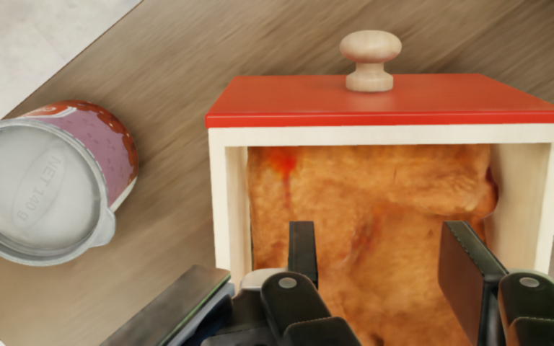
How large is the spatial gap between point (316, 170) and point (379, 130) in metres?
0.043

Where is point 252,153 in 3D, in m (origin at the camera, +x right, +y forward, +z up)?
(-0.010, 0.213, 0.008)

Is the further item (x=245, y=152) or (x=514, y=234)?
(x=245, y=152)

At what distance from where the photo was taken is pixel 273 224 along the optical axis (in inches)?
8.58

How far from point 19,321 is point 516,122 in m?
0.283

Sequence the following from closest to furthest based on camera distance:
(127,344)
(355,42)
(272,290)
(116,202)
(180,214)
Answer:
(127,344) < (272,290) < (355,42) < (116,202) < (180,214)

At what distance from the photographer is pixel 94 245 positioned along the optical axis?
23.3cm

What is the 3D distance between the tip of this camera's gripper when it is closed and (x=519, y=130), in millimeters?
58

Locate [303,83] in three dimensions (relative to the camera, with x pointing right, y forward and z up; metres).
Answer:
(0.011, 0.230, 0.038)

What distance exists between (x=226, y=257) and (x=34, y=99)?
0.150m

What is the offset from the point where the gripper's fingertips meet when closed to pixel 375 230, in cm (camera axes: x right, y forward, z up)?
(0.9, 4.6, 0.1)

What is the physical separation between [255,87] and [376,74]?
0.049 metres

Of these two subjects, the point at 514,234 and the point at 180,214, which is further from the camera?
the point at 180,214

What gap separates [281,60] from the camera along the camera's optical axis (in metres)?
0.263

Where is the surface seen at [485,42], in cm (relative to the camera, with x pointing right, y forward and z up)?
(9.8, 25.8, 6.2)

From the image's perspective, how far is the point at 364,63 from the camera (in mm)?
203

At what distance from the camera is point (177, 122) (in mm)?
274

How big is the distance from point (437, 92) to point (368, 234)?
0.061m

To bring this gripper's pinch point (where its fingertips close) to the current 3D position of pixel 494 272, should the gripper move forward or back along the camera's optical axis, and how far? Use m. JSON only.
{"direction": "back", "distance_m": 0.039}

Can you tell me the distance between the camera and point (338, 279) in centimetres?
22.3

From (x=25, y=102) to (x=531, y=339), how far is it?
25.5 cm

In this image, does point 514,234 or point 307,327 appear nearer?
point 307,327

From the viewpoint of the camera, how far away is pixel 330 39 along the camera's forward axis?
259 mm

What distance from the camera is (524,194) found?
0.628 feet

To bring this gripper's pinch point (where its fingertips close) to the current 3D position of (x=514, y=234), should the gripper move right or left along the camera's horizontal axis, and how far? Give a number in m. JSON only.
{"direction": "right", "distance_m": 0.057}

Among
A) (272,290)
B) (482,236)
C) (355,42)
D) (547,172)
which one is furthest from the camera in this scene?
(482,236)

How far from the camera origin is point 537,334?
95mm
